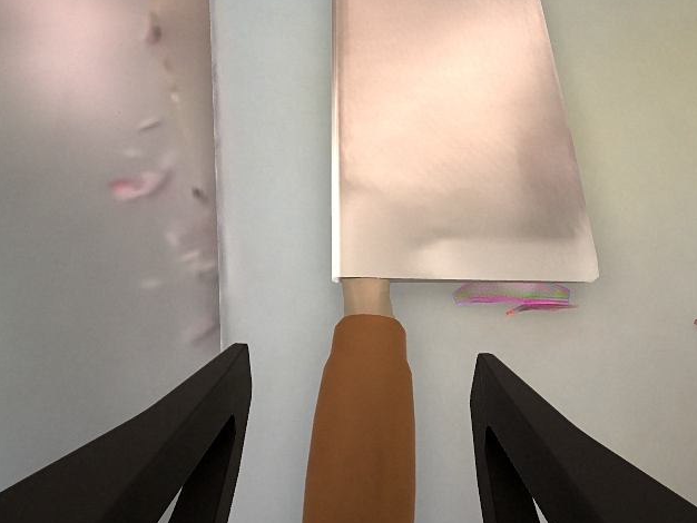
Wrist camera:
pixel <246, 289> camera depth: 183 millimeters.
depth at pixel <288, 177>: 199 millimeters.
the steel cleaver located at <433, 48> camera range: 207 millimeters.
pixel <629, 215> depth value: 191 millimeters.
